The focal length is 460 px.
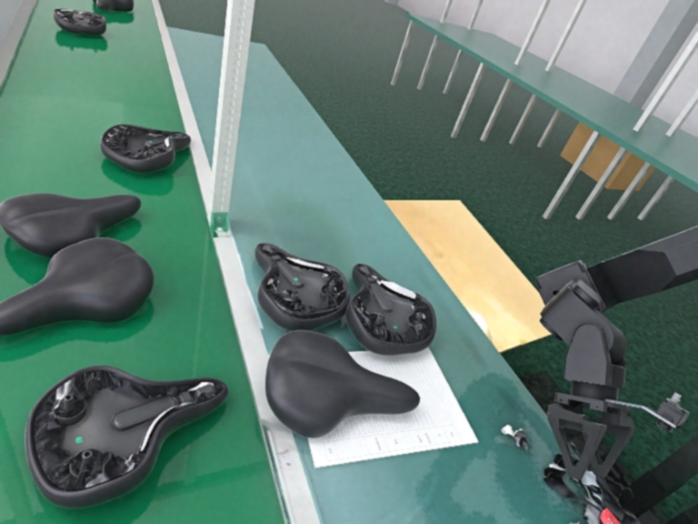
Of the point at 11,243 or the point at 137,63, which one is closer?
the point at 11,243

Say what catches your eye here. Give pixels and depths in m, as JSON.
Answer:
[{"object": "upright seat", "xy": [328, 392], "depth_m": 0.715}, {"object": "black bicycle seat", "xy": [115, 420], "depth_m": 0.624}]

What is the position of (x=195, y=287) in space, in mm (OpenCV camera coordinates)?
(-311, 53, 926)

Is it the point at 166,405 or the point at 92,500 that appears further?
the point at 166,405

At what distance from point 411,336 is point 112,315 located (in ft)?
1.791

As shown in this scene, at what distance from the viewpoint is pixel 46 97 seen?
54.71 inches

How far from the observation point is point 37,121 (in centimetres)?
126.9

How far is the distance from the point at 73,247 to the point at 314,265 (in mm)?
452

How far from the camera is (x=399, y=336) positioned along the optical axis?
89.1 cm

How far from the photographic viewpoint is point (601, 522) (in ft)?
2.403

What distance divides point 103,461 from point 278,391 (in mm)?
241

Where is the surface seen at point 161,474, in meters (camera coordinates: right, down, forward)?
(-0.259, 0.293, 0.630)

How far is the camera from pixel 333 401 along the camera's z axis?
0.710 meters

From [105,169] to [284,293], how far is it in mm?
651

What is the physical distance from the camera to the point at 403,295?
979 millimetres

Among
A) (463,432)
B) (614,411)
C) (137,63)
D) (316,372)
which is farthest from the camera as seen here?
(137,63)

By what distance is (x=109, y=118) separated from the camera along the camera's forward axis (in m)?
1.390

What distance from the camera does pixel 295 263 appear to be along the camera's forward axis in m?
0.973
